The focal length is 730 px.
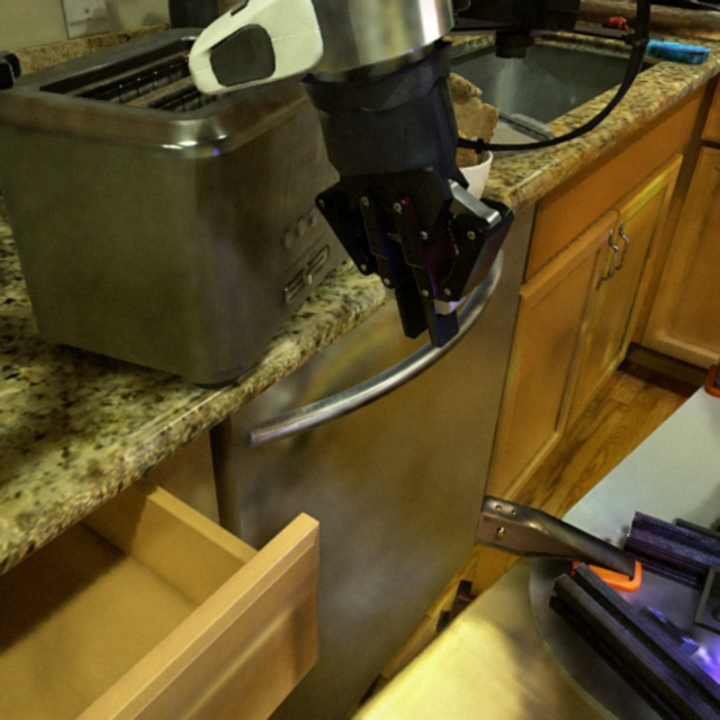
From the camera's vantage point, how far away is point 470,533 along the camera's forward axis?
4.487 ft

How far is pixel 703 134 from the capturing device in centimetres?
168.0

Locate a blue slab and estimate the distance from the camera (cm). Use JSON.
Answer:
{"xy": [666, 47], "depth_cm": 146.9}

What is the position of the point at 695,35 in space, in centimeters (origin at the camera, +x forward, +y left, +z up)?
(165.3, -76.5, 73.9)

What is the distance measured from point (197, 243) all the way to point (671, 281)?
5.694 feet

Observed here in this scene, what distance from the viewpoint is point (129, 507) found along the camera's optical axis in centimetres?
56.7

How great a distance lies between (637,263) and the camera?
172.9 centimetres

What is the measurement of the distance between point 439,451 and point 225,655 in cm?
65.1

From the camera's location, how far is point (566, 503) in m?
1.708

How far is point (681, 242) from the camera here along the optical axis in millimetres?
1857

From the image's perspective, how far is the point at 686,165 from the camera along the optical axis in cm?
178.5

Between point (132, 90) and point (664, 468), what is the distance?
49.0cm

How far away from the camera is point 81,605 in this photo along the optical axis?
0.574m

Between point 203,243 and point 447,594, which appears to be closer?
point 203,243

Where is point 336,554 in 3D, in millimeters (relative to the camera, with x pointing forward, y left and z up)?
(891, 28, -238)

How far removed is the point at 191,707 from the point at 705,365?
186.5 centimetres

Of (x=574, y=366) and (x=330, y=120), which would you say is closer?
(x=330, y=120)

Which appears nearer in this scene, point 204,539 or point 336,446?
point 204,539
